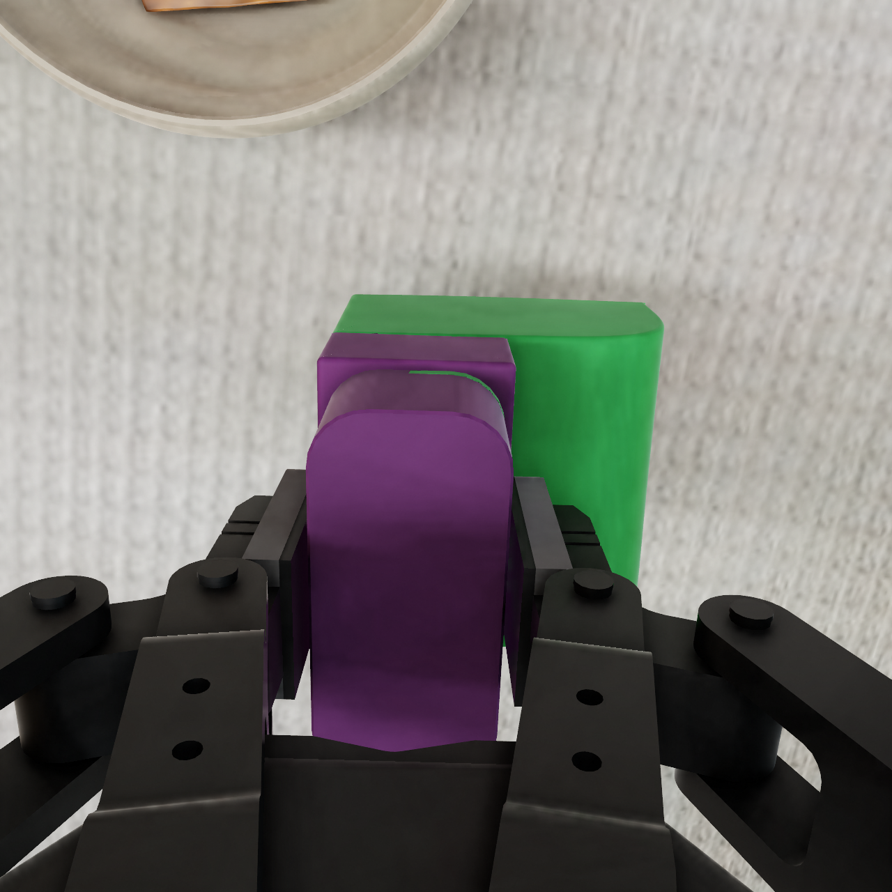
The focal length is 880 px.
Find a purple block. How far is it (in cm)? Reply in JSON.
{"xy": [423, 460], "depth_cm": 11.8}
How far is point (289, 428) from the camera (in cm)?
24.6
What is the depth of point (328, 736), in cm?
13.3
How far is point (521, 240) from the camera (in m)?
0.23
